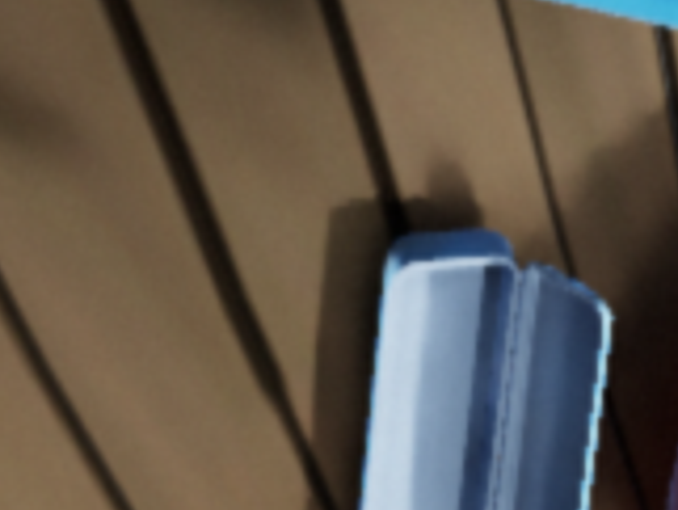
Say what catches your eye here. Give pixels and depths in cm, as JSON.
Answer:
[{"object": "blue glasses case", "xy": [423, 318], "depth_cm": 28.5}]

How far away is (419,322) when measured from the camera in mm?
285

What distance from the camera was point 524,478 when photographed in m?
0.275

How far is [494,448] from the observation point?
0.278 m

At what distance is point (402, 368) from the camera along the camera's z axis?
0.291 meters

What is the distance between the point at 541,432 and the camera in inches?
10.33

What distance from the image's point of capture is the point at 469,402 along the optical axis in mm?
300

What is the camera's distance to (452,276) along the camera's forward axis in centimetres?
28.1
